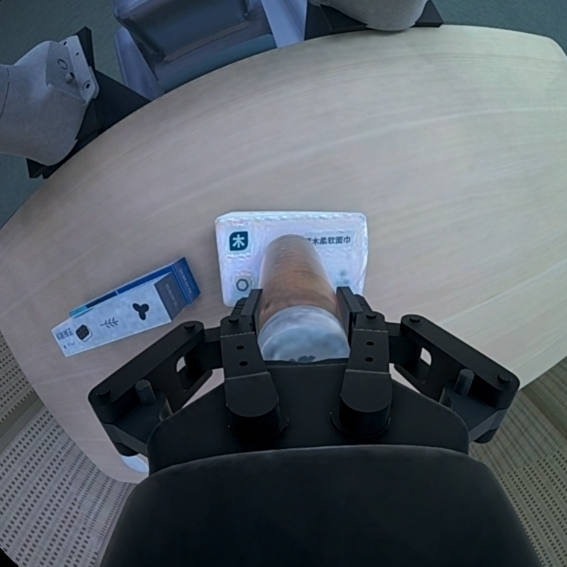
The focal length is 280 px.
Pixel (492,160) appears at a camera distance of 11.3 in.
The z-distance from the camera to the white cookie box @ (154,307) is 10.6 in.
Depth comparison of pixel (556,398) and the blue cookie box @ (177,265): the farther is pixel (556,398).
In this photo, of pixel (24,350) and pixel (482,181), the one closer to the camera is pixel (482,181).
